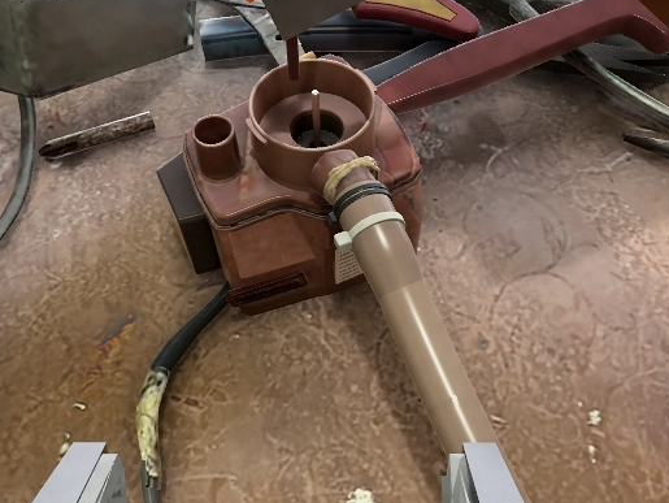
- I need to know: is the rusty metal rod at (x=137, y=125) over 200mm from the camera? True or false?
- True.
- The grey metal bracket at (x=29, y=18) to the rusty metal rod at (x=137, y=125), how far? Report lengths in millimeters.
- Around 74mm.
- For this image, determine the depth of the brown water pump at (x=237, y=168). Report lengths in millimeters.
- Around 241mm.
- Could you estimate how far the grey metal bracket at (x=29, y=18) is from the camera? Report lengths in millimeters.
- Around 251mm.
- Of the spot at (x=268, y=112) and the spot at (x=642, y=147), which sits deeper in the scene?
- The spot at (x=642, y=147).
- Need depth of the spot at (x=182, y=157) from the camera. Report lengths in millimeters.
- Around 263mm.
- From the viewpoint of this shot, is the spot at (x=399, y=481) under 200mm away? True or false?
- False.
